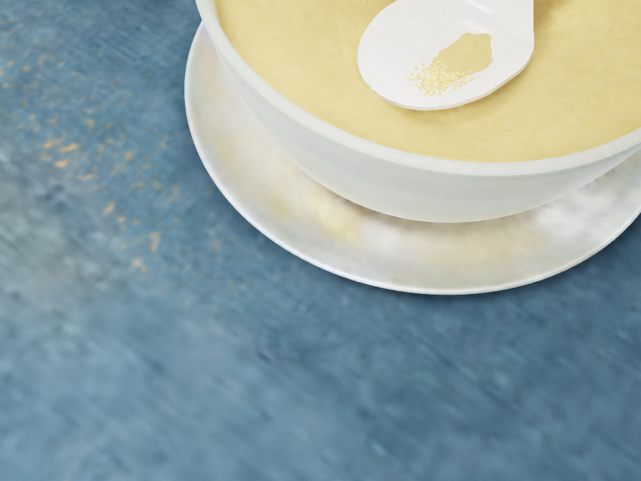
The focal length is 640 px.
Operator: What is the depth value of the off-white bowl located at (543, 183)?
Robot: Around 0.118 m
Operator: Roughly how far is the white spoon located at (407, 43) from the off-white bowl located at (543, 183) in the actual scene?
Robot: Around 0.051 m
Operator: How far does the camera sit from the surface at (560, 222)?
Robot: Around 0.171 m
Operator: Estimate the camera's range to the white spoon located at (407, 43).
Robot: Around 0.148 m
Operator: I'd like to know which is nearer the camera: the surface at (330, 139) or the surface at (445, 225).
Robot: The surface at (330, 139)
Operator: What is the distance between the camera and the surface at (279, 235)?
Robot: Around 0.161 m
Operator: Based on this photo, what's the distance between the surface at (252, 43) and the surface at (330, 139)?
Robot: Around 0.039 m
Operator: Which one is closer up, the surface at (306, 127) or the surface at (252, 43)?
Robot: The surface at (306, 127)
